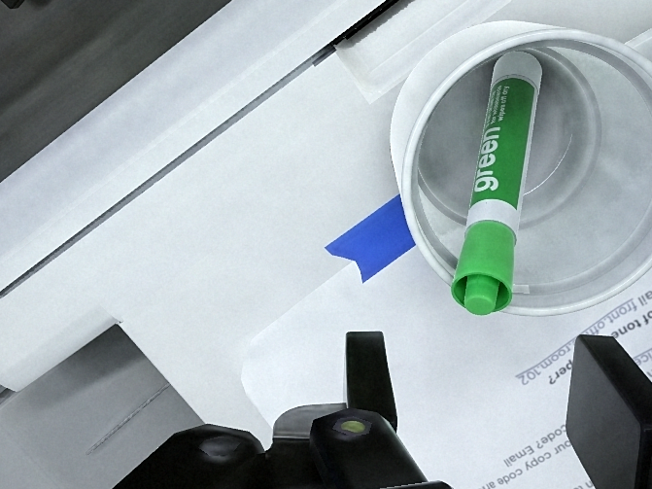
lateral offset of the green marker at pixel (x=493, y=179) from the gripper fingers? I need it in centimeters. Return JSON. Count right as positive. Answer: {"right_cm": 2.6}
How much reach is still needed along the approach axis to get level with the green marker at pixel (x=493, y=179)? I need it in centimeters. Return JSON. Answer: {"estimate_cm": 12.3}
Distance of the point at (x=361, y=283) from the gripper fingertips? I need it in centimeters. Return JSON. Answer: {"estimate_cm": 22.5}
